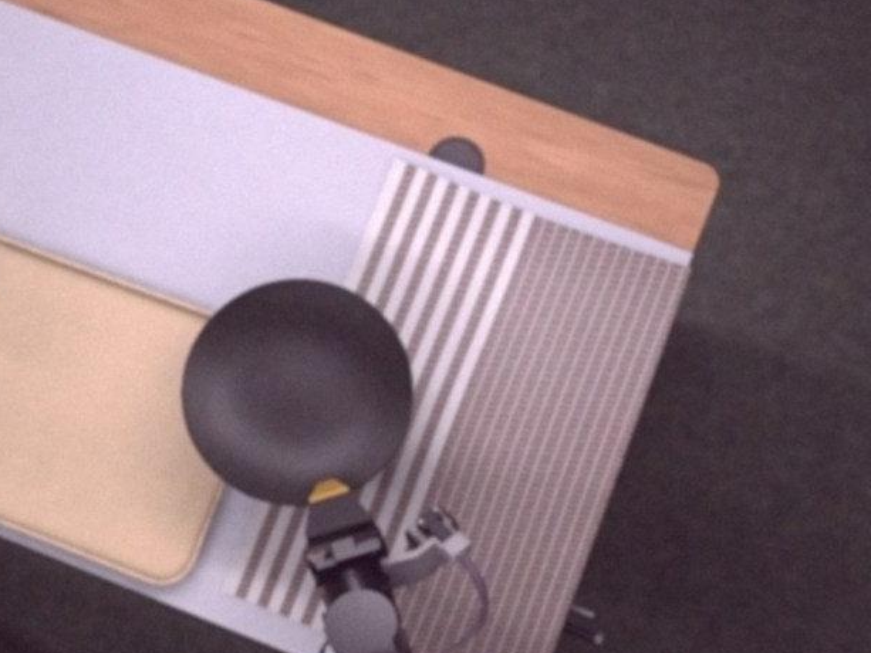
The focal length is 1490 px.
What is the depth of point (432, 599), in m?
1.401
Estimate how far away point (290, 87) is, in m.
1.528
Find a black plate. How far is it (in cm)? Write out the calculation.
Location: (273, 399)
Edges: (180, 392), (413, 392)
Size in the image = 413 - 180 = 233 px
Actual size ~ 20.9 cm
Distance from the camera = focal length * actual size / size in the image = 1490 * 20.9 / 233 = 133.7 cm
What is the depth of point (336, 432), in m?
1.343
